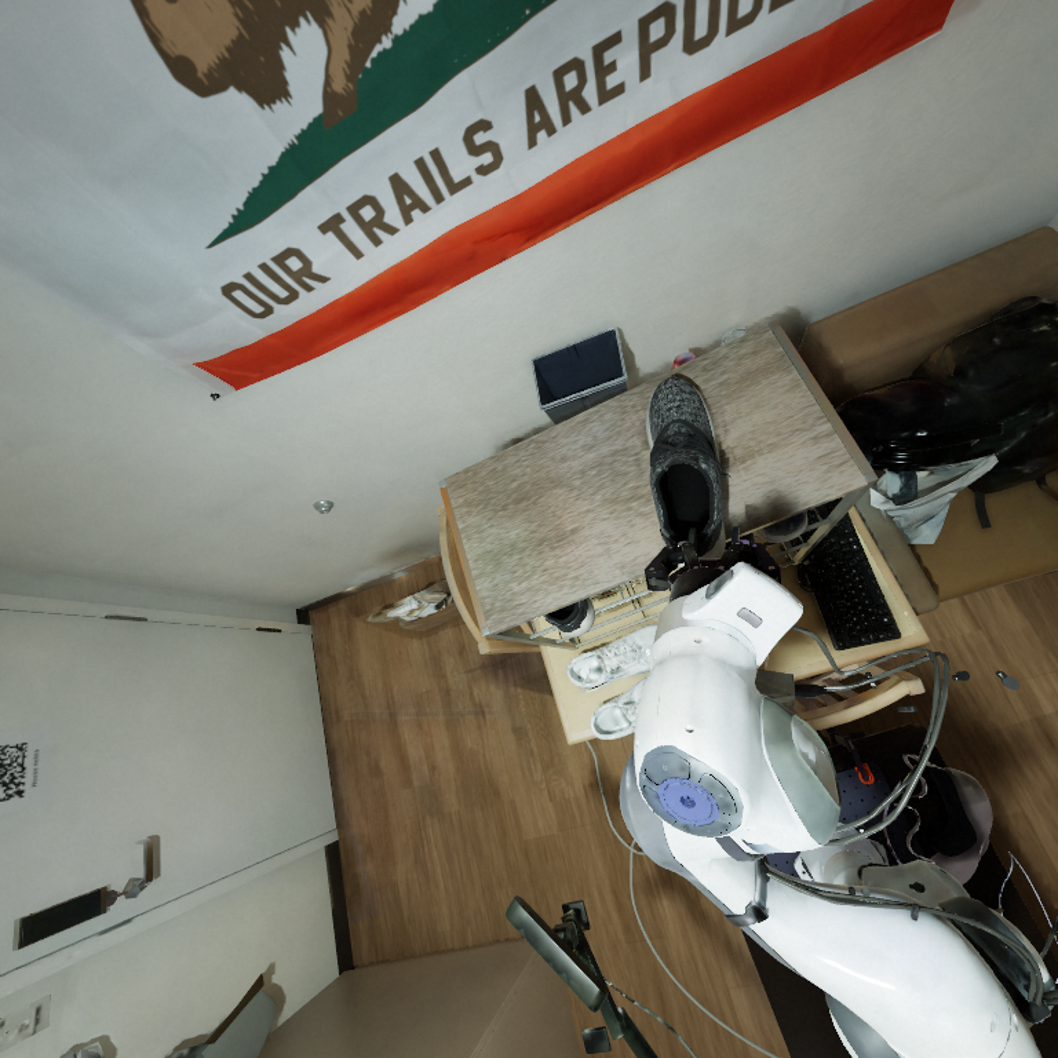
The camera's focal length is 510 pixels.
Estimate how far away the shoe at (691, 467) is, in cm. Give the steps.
Actual size ~ 9.8 cm
Edges: (650, 470), (721, 466)
Size in pixels = sqrt((721 - 650)**2 + (470 - 466)**2) = 71 px
Distance from the camera = focal length * actual size / size in pixels = 510 * 9.8 / 71 = 70.4 cm
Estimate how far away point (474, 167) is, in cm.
77.6
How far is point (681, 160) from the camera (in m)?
0.874
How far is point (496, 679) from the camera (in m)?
2.242
